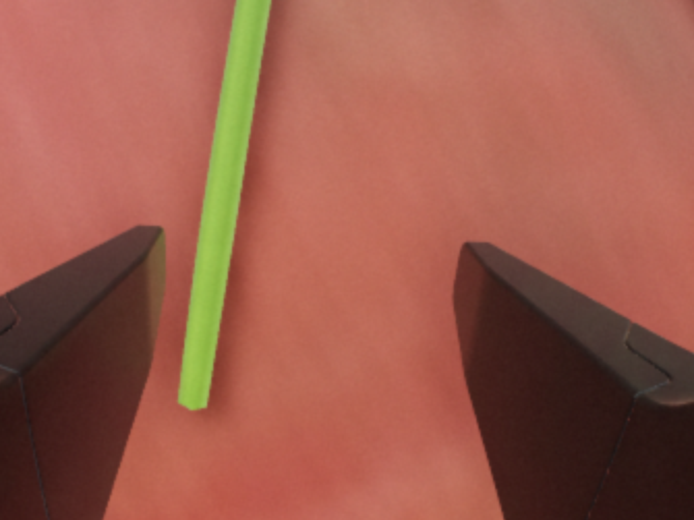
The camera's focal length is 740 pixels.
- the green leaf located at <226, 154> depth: 13.1 cm
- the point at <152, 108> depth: 13.3 cm
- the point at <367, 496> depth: 13.8 cm
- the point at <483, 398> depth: 9.8 cm
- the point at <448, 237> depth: 13.9 cm
